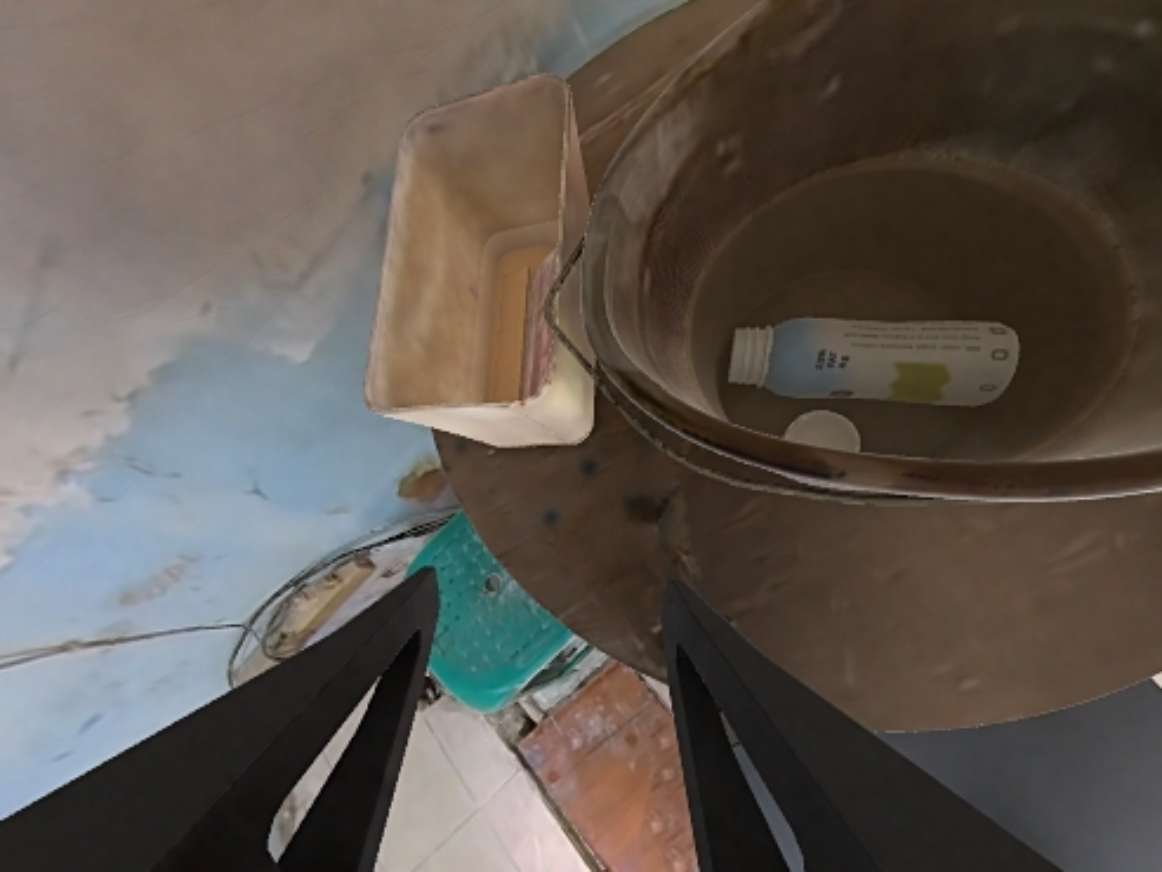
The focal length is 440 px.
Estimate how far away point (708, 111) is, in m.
0.20
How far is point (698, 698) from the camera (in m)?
0.09
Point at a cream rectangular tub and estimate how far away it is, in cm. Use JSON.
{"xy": [465, 170], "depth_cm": 31.4}
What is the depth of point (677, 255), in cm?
23.3
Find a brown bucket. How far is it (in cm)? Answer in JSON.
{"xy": [826, 220], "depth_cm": 23.9}
